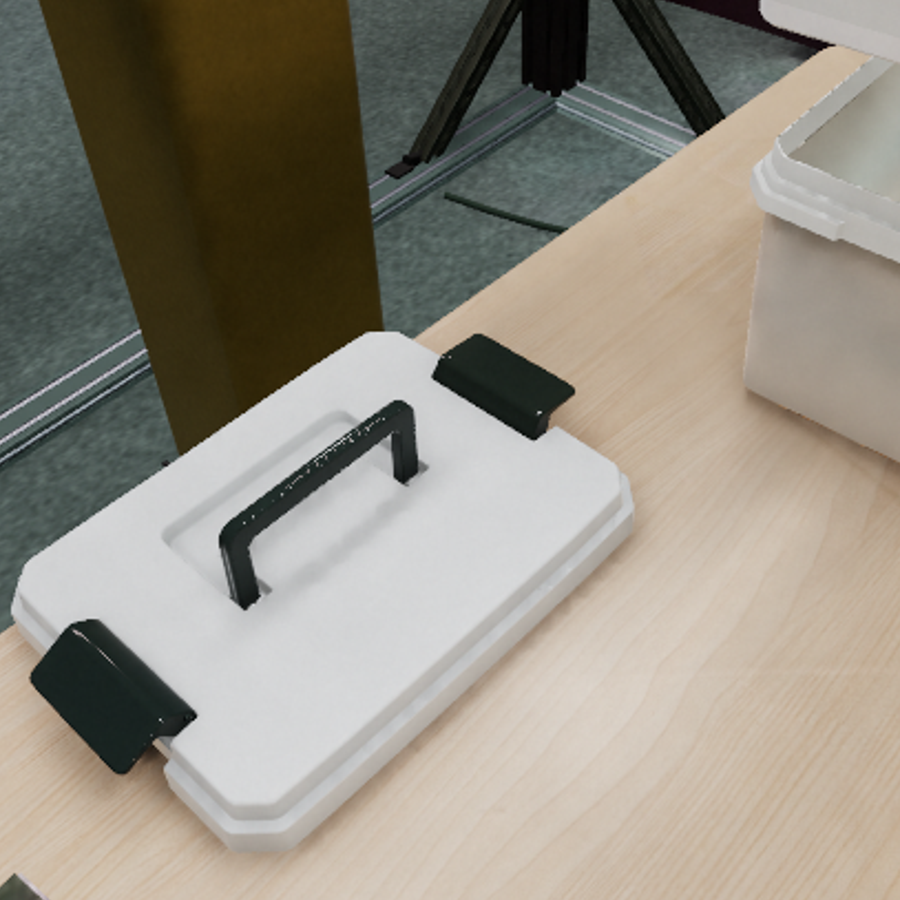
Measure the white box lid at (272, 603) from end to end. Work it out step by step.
True size: about 26.4 cm
Edge pixels: (101, 758), (538, 364)
Size in pixels = sqrt((538 - 101)^2 + (758 - 364)^2) = 588 px
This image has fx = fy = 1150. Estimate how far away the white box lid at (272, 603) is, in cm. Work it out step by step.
Distance from the camera = focal length * true size / size in pixels = 1150 * 26.4 / 588 = 51.6 cm
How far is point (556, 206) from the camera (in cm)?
177.7
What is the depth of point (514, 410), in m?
0.542
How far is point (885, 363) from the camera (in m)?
0.518
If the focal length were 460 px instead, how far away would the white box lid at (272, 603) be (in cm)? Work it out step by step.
Distance from the camera = focal length * true size / size in pixels = 460 * 26.4 / 588 = 20.7 cm
